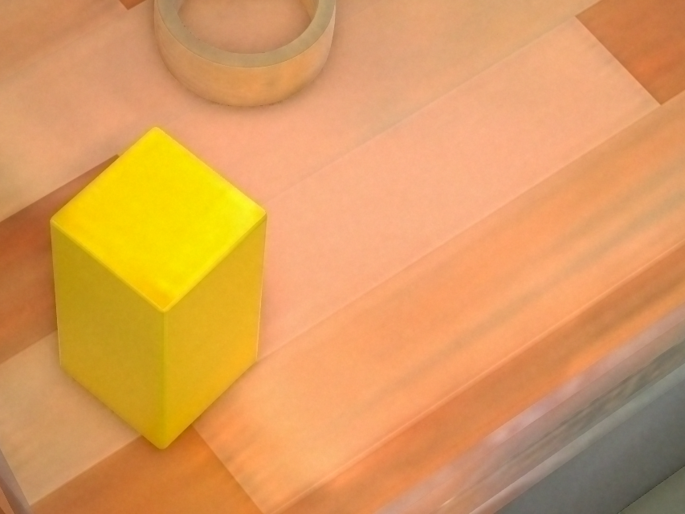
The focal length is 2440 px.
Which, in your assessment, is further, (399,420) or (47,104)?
(47,104)

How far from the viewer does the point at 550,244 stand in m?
0.53

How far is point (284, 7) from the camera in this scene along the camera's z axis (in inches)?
21.97

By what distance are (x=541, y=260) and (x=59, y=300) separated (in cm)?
11.0

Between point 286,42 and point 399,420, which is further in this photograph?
point 286,42

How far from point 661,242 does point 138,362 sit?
0.13 m

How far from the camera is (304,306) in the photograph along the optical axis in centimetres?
51.8

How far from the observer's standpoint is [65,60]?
0.55m

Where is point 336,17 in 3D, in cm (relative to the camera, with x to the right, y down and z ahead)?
(-0.1, -5.5, 55.8)

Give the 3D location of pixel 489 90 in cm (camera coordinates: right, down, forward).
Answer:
(3.3, -3.8, 55.0)

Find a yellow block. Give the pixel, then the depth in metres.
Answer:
[148, 351], 0.465 metres

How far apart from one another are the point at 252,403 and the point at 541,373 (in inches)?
2.42

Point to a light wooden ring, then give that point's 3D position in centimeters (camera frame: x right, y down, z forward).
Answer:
(310, 49), at (-0.7, -4.5, 53.4)

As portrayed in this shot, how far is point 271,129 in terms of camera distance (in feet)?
1.77

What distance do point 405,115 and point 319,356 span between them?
6.5cm

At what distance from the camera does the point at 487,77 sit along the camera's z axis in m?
0.55

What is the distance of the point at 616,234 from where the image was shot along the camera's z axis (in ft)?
1.75

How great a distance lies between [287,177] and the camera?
53.4cm
